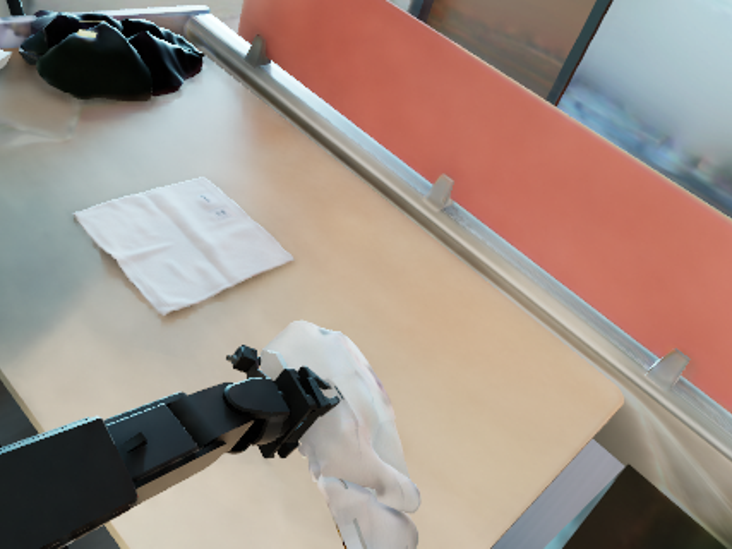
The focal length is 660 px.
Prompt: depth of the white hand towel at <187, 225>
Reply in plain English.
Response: The camera is separated from the white hand towel at <187, 225> by 4.2 ft.

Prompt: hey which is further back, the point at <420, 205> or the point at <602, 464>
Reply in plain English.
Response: Between the point at <420, 205> and the point at <602, 464>, the greater distance from the camera belongs to the point at <602, 464>.

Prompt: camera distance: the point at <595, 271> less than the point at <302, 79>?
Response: yes

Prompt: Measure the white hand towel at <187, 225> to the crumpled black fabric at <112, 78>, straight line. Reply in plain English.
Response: As the crow flies, the white hand towel at <187, 225> to the crumpled black fabric at <112, 78> is 1.6 ft.

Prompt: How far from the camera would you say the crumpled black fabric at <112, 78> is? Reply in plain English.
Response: The camera is separated from the crumpled black fabric at <112, 78> by 5.0 ft.

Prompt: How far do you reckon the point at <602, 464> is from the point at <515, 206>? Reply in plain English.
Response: The direct distance between the point at <602, 464> and the point at <515, 206> works out to 3.9 ft.

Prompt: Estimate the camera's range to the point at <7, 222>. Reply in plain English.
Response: The camera sees the point at <7, 222> at a depth of 3.8 ft.

